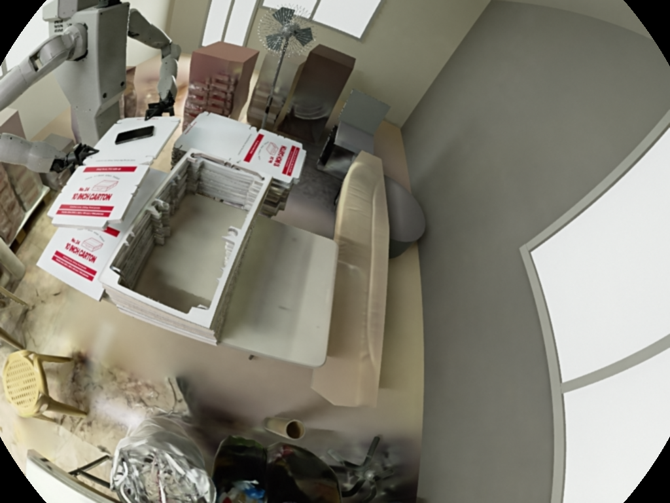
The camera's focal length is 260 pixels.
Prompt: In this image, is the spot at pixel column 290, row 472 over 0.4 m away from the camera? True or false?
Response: True.

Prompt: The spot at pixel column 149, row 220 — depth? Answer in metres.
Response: 0.767 m.

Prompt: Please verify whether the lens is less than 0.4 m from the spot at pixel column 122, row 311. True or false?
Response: False.

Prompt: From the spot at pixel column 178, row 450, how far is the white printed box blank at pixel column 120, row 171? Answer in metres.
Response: 0.983 m.

